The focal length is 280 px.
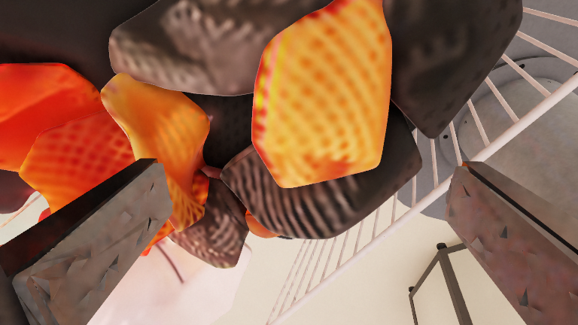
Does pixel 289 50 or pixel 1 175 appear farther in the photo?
pixel 1 175

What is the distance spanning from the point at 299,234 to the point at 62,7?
190 millimetres

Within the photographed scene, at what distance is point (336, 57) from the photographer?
0.389ft

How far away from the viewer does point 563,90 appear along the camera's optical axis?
207 millimetres

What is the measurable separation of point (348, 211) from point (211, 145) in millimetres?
119

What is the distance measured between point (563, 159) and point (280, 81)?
0.40 metres

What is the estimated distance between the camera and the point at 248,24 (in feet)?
0.42

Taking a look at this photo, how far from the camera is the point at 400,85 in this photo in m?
0.13

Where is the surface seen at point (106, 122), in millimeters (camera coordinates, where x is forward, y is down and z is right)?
(187, -27, -121)

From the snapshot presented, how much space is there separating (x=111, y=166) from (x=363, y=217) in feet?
0.57

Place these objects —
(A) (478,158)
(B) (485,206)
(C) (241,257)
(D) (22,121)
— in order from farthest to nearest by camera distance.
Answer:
(C) (241,257) > (A) (478,158) > (D) (22,121) > (B) (485,206)

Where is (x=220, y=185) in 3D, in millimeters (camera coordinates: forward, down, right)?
(220, 18, -53)

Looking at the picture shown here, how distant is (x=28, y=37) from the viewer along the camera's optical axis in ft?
0.55

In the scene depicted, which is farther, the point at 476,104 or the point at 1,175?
the point at 476,104

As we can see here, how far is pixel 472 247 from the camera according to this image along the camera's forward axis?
0.06 meters

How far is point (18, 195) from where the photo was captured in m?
0.26

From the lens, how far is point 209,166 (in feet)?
0.77
